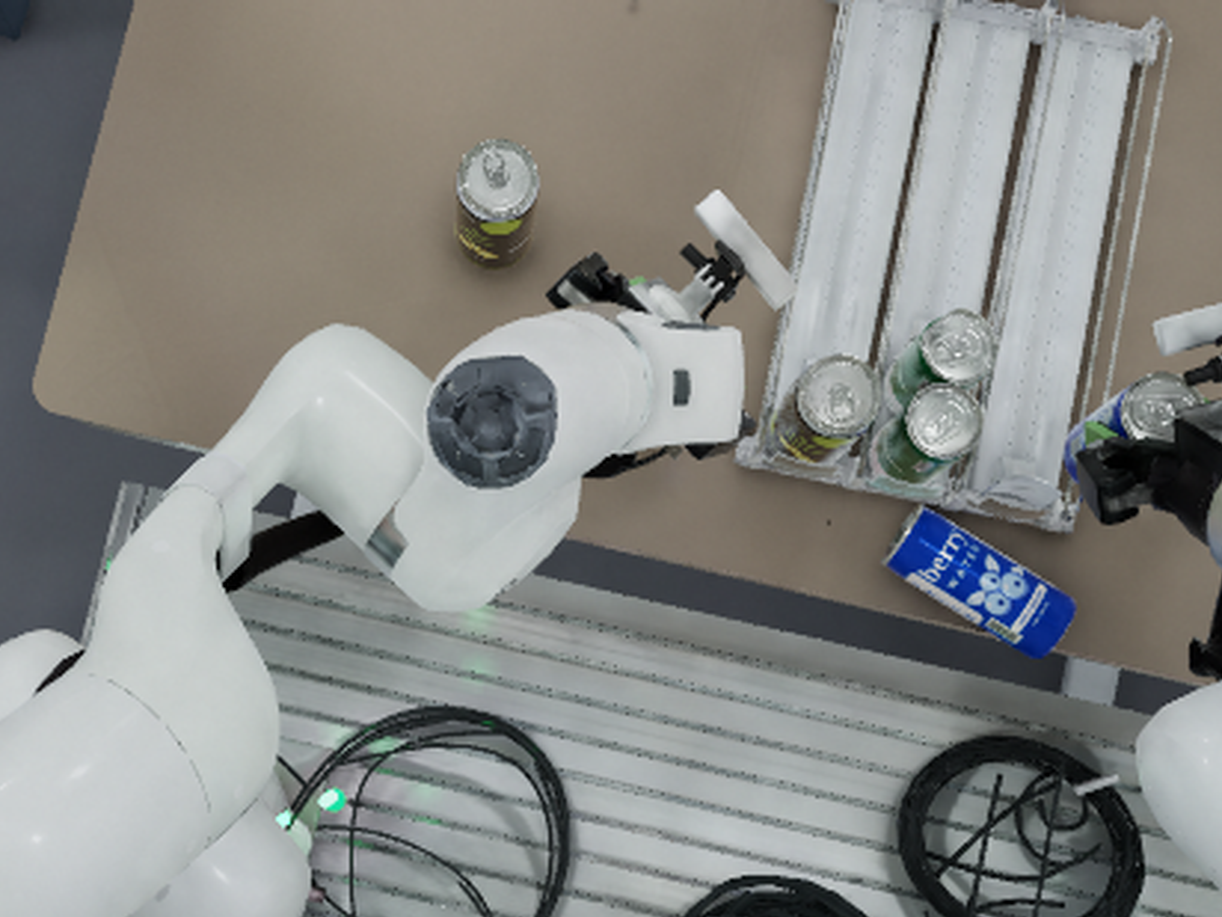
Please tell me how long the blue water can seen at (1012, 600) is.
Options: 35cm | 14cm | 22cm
14cm
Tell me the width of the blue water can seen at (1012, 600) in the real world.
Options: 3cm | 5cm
5cm
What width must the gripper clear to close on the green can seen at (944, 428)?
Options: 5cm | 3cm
5cm
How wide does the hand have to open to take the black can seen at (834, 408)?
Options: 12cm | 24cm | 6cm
6cm
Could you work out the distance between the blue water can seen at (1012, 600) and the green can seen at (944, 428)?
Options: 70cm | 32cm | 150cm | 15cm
15cm
